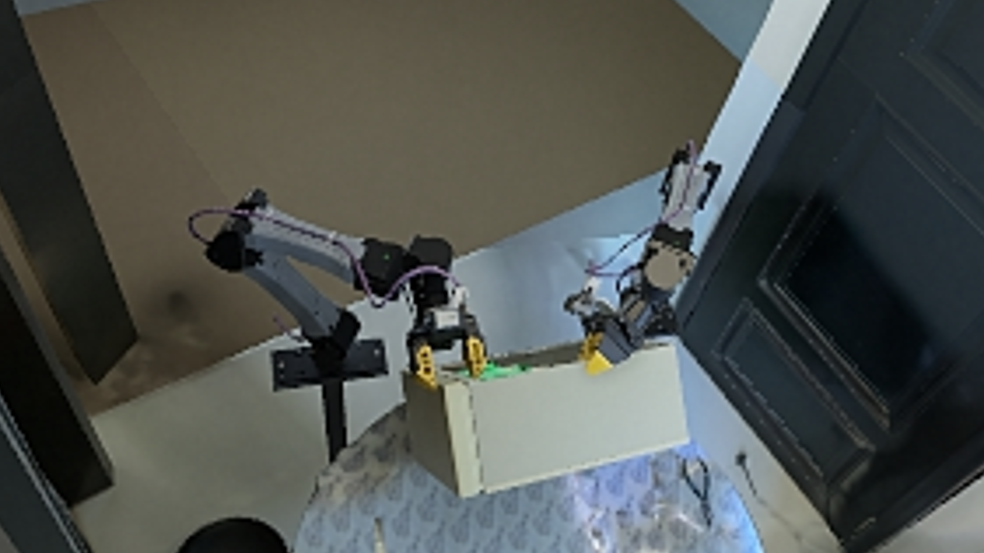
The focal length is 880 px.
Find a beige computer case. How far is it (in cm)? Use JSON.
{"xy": [456, 435], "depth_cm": 129.5}
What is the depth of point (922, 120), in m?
1.749
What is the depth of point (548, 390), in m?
1.358
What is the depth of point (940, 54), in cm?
167.1
